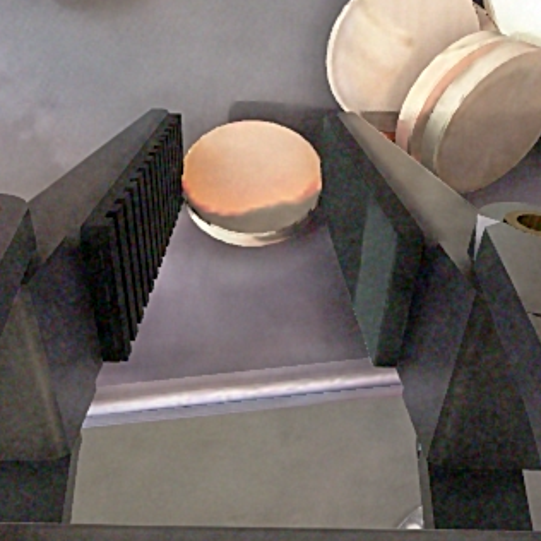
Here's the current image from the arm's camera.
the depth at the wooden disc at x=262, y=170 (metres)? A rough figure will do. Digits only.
0.11

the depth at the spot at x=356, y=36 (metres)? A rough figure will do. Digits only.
0.10

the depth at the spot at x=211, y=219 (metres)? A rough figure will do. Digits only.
0.10

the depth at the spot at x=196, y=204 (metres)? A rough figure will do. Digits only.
0.11

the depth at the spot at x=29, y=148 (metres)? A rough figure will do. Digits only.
0.12

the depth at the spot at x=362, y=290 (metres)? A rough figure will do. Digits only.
0.07

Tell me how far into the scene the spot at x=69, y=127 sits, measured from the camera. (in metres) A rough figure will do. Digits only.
0.12

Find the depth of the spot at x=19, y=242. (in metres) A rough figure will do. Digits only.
0.04

